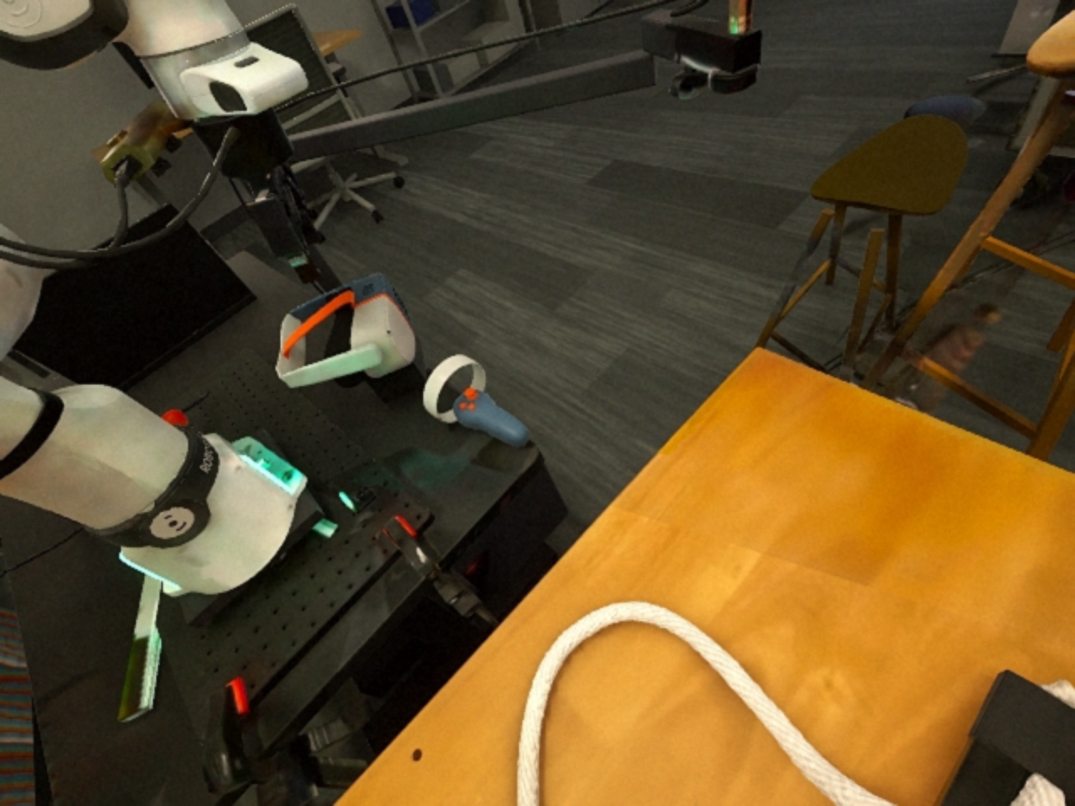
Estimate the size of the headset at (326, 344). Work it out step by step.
True size ≈ 18.4 cm
Edges: (277, 364), (407, 312)
Size in the image = √((407 - 277)² + (364 - 312)²) = 140 px
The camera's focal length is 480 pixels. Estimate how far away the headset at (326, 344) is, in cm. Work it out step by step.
Depth = focal length × true size / size in the image = 480 × 18.4 / 140 = 63.1 cm
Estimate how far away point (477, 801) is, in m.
0.392
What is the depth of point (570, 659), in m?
0.437
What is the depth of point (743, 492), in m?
0.485
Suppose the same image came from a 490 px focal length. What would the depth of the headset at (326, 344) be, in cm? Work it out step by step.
Depth = focal length × true size / size in the image = 490 × 18.4 / 140 = 64.4 cm
